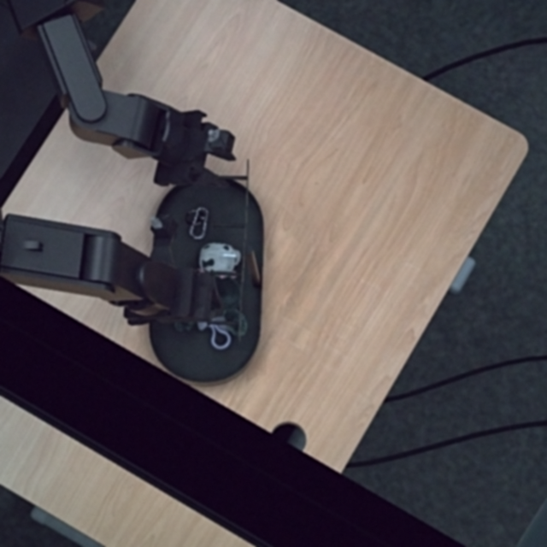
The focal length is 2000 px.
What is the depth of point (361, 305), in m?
2.767
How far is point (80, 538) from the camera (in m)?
3.289
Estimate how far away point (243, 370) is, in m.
2.727
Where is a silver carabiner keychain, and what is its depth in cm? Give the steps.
Position in the image: (194, 224)
Edge pixels: (196, 209), (196, 240)
Apparent size = 240 - 209 = 31 px
Real size ~ 4.3 cm
Depth = focal length * real size / apparent size = 2000 * 4.3 / 31 = 277.4 cm
